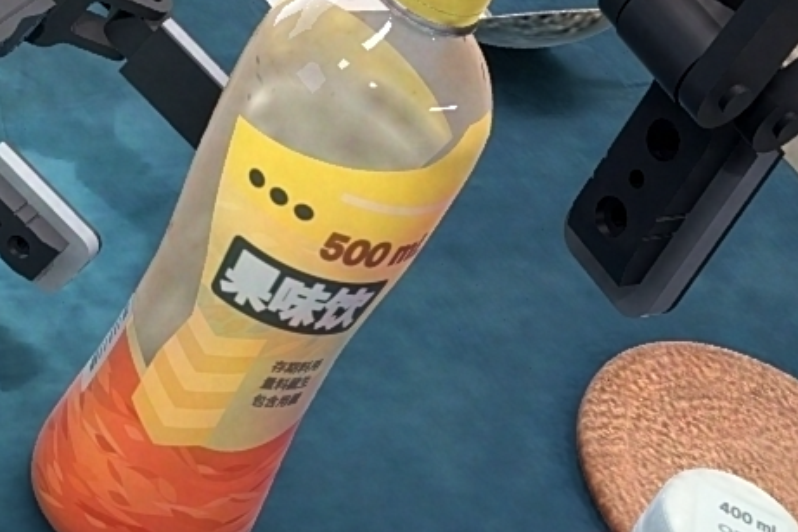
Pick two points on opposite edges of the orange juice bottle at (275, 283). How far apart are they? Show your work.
Actual size ≈ 5.8 cm
Opposite edges: (170, 221), (354, 331)
Size in pixels = √((354 - 170)² + (331 - 221)²) = 214 px
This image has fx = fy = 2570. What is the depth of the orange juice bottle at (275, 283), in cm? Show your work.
Depth = focal length · actual size / size in pixels = 2570 · 5.8 / 214 = 69.7 cm
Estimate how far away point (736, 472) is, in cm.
91.4
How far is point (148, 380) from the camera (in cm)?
70.4
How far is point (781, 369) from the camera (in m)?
0.992
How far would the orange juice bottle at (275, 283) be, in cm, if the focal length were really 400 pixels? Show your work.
Depth = focal length · actual size / size in pixels = 400 · 5.8 / 214 = 10.8 cm
